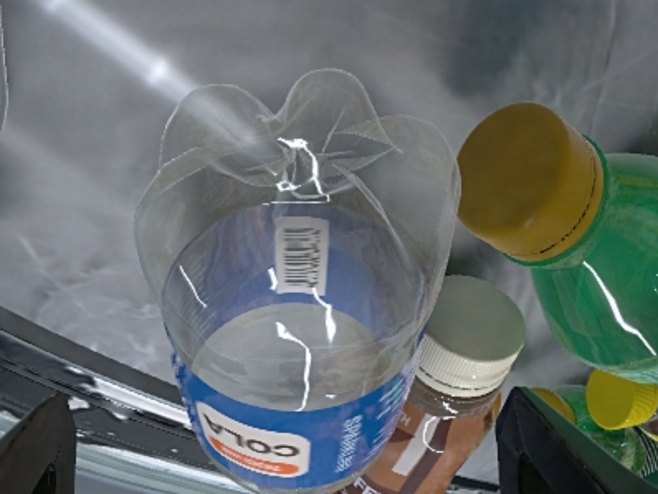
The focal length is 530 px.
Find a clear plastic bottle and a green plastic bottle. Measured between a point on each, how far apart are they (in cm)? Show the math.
Clear plastic bottle: pixel (309, 281), depth ≈ 7.0 cm
Green plastic bottle: pixel (642, 285), depth ≈ 9.7 cm
Difference in the image plane ≈ 7.5 cm
Depth difference = 9.7 − 7.0 = 2.7 cm
Straight-line distance = √(difference in the image plane² + depth difference²) = √(7.5² + 2.7²) = 8.0 cm
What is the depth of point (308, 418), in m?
0.094
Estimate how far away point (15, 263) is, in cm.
14.0
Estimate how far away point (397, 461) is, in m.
0.159
